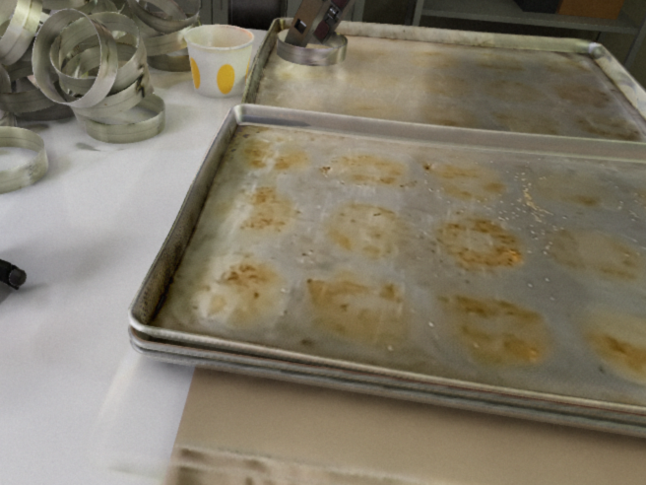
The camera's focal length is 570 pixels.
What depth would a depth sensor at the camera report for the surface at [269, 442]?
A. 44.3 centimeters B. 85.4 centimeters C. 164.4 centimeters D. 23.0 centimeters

A

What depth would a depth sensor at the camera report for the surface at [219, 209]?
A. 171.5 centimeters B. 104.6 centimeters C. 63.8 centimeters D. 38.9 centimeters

C

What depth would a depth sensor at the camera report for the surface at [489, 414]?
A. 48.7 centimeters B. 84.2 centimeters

A

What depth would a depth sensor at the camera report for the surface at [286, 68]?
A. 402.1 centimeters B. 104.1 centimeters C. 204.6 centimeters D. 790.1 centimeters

B

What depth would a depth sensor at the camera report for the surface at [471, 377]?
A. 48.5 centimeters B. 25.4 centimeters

A

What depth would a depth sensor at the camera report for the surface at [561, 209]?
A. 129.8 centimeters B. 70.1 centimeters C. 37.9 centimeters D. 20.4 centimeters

B

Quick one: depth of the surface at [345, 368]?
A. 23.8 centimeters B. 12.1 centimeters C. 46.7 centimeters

C

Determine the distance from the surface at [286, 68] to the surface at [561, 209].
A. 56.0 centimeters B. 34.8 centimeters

A

